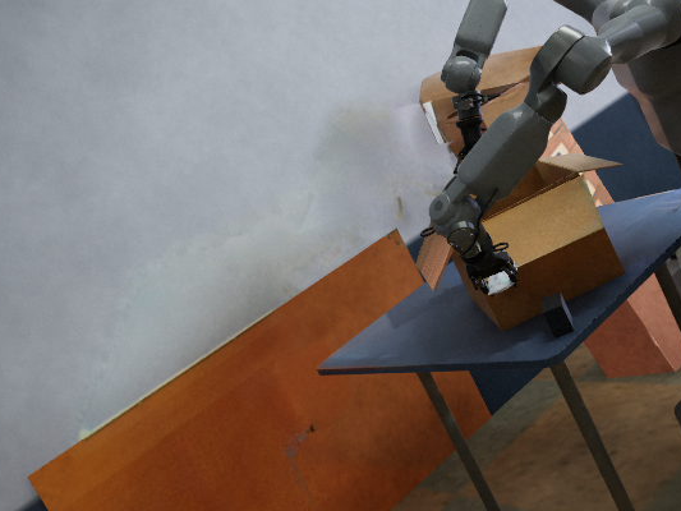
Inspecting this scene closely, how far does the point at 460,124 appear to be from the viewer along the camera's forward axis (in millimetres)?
2150

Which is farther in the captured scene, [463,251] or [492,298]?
[492,298]

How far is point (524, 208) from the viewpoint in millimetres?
2042

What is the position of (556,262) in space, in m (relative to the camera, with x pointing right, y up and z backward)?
(0.534, -0.017, -2.087)

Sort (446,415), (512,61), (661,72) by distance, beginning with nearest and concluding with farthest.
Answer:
(661,72) < (446,415) < (512,61)

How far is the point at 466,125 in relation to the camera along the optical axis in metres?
2.15

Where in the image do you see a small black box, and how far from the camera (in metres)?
[560,316], 1.906 metres

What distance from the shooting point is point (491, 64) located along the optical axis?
3.21 meters

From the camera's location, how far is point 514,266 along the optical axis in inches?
70.15

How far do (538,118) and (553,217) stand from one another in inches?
20.74

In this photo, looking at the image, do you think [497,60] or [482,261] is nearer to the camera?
[482,261]

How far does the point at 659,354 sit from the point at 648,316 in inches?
5.93

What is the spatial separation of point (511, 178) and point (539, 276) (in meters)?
0.58

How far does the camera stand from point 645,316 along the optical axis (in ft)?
10.27

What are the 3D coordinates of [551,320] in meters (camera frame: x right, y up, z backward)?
(0.478, -0.146, -1.913)

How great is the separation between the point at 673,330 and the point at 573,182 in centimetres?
141.6

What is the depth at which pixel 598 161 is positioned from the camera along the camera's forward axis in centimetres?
216.0

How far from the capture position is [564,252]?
2.08 meters
